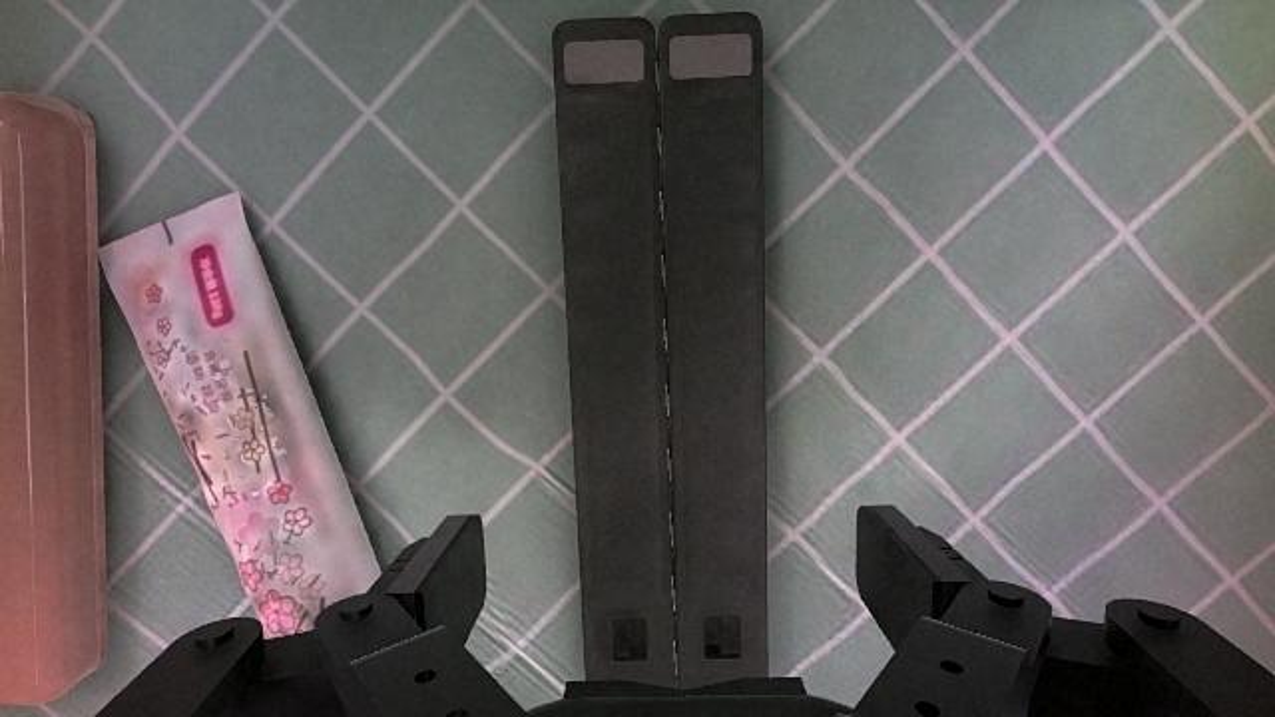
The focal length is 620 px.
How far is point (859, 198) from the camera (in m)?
0.20
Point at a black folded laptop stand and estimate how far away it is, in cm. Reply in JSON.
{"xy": [614, 210], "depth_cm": 18.1}
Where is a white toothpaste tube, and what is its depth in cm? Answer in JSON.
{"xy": [297, 522], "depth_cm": 18.8}
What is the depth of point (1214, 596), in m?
0.21
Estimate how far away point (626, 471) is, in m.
0.19
